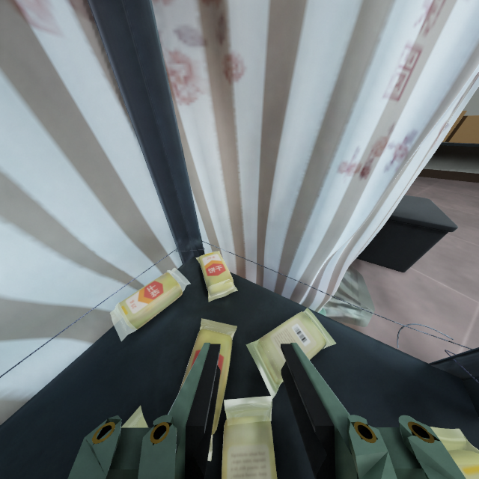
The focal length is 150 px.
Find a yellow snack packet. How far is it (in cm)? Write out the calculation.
Position in the image: (253, 456)
Edge pixels: (223, 437), (272, 437)
Apparent size = 272 - 223 = 49 px
Physical size ~ 3.5 cm
Depth = focal length * physical size / apparent size = 150 * 3.5 / 49 = 10.7 cm
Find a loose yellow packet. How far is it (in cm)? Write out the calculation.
Position in the image: (213, 282)
Edge pixels: (204, 278), (228, 270)
Apparent size = sqrt((228 - 204)**2 + (278 - 270)**2) = 25 px
Physical size ~ 3.7 cm
Depth = focal length * physical size / apparent size = 150 * 3.7 / 25 = 22.2 cm
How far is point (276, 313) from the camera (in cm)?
19.4
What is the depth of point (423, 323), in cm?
58.2
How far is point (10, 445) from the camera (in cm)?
11.6
